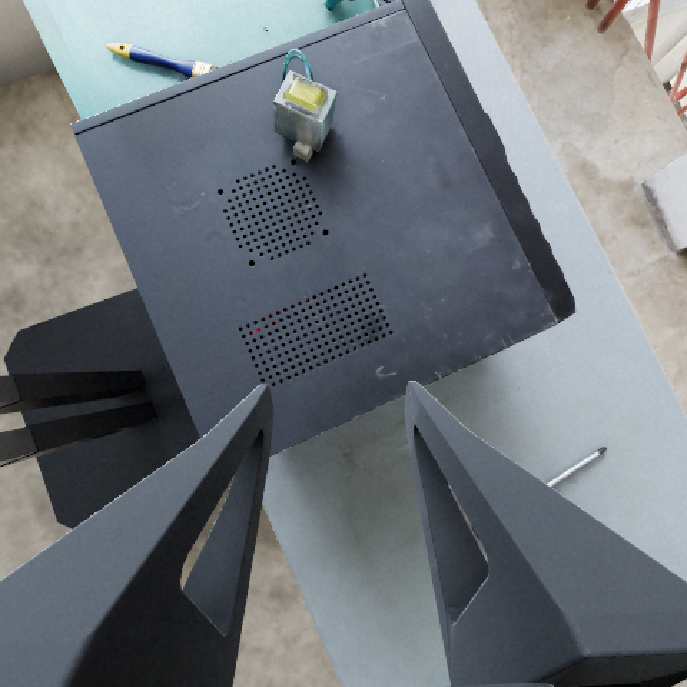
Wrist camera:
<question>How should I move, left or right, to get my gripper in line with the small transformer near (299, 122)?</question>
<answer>left</answer>
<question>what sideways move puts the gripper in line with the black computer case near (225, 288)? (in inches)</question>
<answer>4.0 inches left</answer>
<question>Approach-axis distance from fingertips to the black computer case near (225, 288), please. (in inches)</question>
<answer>7.0 inches</answer>
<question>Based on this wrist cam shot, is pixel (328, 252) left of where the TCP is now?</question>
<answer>yes</answer>
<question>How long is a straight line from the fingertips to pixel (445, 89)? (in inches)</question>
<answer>13.1 inches</answer>
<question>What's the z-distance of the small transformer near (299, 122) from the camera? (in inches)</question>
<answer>10.4 inches</answer>
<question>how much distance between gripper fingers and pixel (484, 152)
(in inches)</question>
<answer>11.8 inches</answer>
